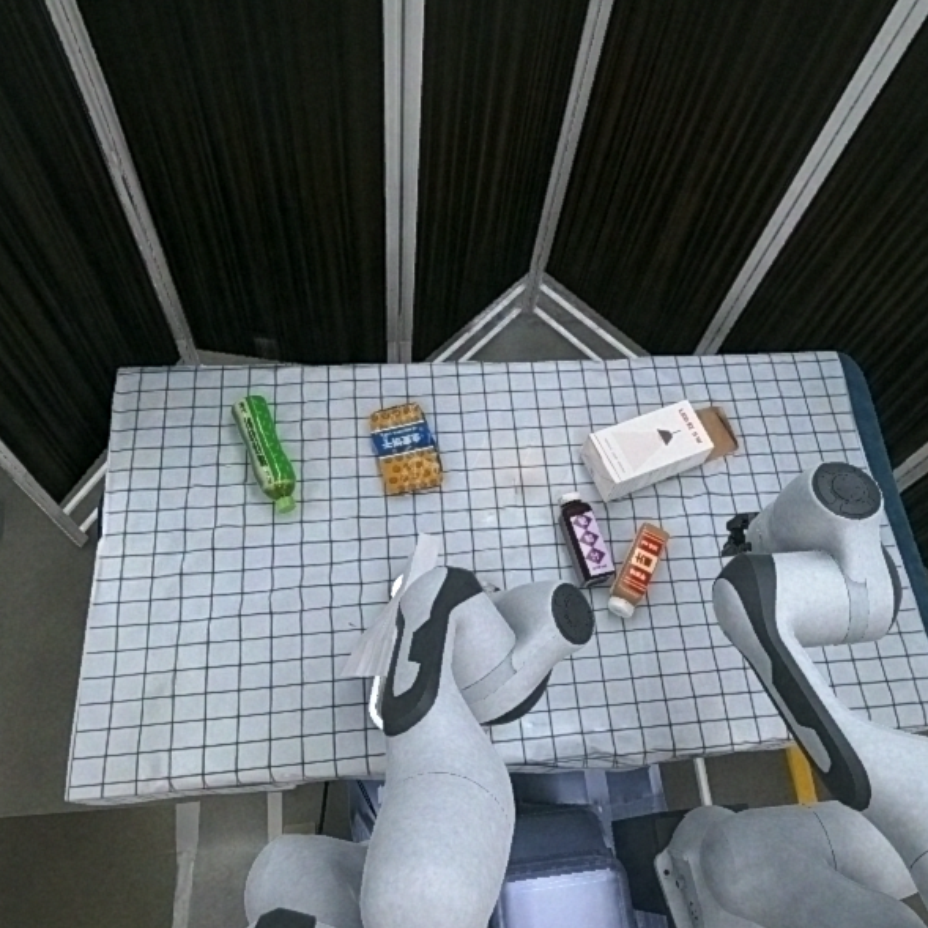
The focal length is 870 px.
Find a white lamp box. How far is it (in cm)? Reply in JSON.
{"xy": [697, 437], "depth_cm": 152.1}
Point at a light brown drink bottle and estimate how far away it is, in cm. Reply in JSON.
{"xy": [634, 575], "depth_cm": 143.0}
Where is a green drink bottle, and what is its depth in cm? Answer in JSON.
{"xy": [259, 430], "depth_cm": 146.9}
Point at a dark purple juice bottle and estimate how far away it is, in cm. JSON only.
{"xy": [579, 541], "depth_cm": 144.5}
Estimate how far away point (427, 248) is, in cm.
179.8
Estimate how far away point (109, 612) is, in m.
1.37
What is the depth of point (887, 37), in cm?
131.4
